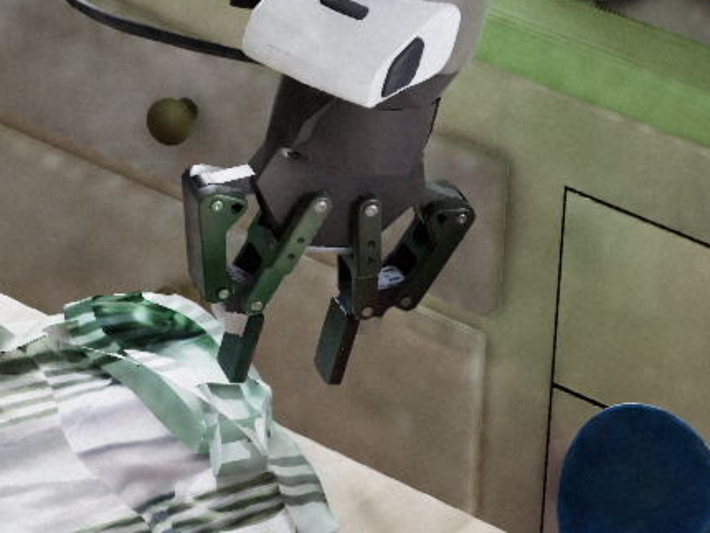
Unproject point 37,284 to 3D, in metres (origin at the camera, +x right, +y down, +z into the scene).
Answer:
(-0.216, 0.012, 2.412)

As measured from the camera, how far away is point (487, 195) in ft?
6.926

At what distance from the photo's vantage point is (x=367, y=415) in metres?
2.271

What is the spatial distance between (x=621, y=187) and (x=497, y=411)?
0.211m

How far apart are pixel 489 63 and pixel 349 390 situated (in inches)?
12.62

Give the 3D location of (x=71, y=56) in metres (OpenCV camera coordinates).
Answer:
(-0.182, -0.135, 2.279)

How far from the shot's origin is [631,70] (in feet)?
6.462

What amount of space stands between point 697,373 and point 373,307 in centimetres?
49.8

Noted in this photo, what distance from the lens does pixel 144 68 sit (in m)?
2.242

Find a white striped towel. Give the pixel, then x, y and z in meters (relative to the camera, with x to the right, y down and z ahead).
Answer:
[123, 517], at (-0.105, 0.113, 1.603)

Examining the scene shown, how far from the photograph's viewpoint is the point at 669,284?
2.074 m

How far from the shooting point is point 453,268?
2.156 meters

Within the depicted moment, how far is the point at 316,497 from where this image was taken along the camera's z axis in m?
1.619

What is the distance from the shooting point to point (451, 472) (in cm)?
224.7

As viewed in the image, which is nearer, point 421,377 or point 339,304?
point 339,304

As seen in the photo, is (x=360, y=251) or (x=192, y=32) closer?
(x=360, y=251)

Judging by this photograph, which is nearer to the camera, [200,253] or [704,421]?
[200,253]
